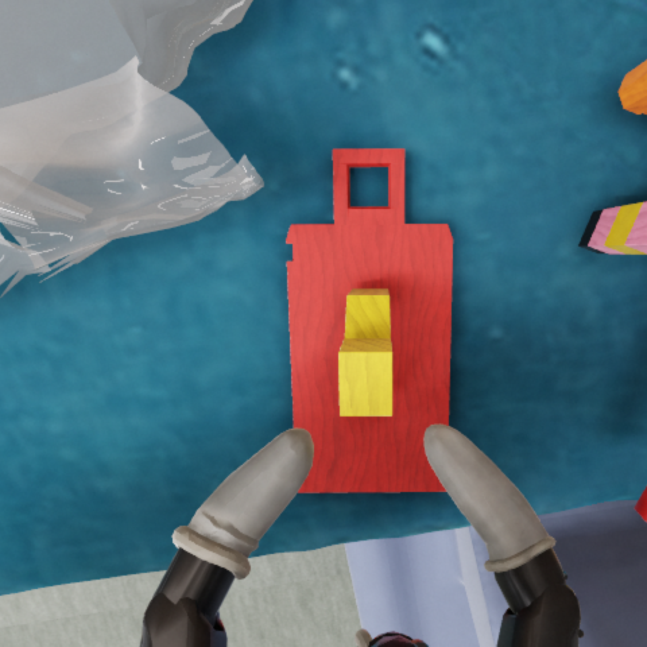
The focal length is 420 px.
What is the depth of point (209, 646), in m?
0.091
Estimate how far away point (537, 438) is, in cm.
20.2
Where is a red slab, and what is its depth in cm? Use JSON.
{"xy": [383, 361], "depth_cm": 12.5}
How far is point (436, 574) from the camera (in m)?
0.677
